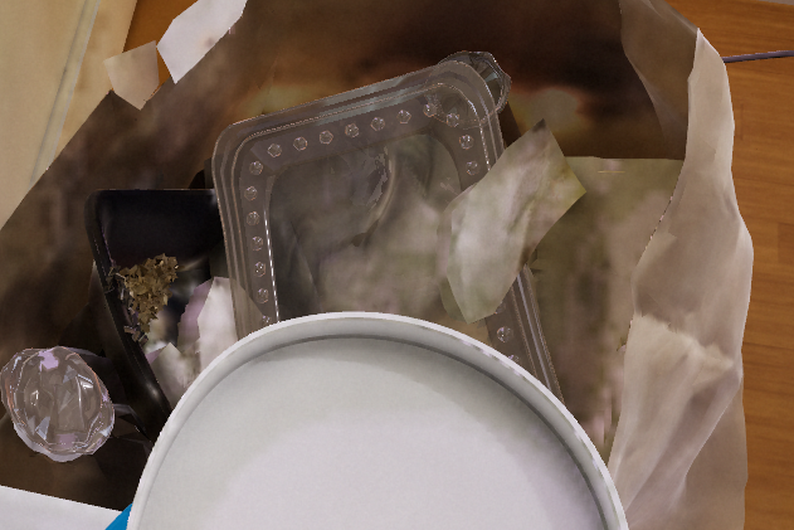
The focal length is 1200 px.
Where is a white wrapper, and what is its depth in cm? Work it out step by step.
Pixel: (511, 212)
Edges: (441, 297), (558, 143)
Span in the image = sqrt((558 - 441)**2 + (297 - 143)**2) = 193 px
True span ~ 8.5 cm
Distance from the camera = focal length * true span / span in the image = 1200 * 8.5 / 193 = 52.8 cm
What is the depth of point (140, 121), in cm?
52.8
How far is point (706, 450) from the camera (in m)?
0.665
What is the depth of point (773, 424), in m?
1.350
